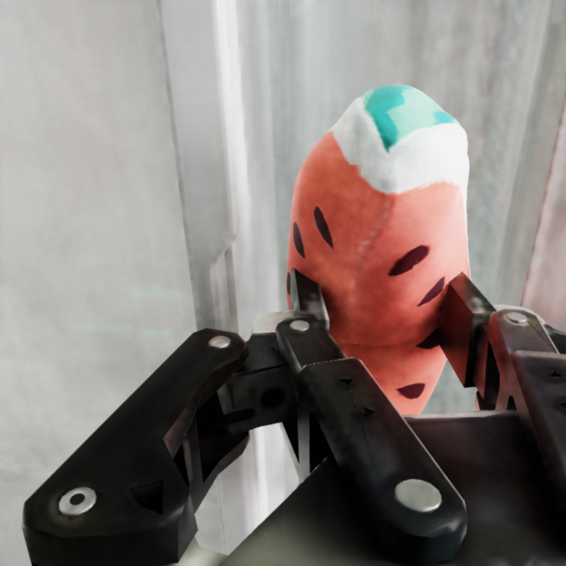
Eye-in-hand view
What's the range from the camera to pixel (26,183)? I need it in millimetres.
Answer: 284 millimetres
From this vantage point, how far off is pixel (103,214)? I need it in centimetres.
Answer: 28.8 centimetres
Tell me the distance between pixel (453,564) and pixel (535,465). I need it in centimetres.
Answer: 2.4 centimetres
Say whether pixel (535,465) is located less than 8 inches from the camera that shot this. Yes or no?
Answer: yes
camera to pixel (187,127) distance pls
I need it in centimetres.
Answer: 14.3 centimetres
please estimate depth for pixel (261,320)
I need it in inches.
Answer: 5.6 inches
